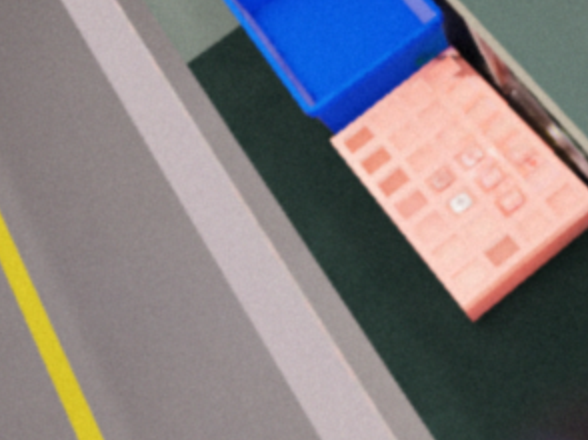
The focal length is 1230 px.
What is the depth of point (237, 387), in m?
3.288
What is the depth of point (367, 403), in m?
1.081
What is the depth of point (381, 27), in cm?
283.4
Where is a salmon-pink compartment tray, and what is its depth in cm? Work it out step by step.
Position in the image: (415, 135)
Opposite edges: (398, 225), (525, 123)
Span in the image = sqrt((525 - 398)**2 + (225 - 123)**2) = 163 px
Actual span ~ 32.8 cm
Depth = focal length * actual span / span in the image = 1230 * 32.8 / 163 = 247.5 cm
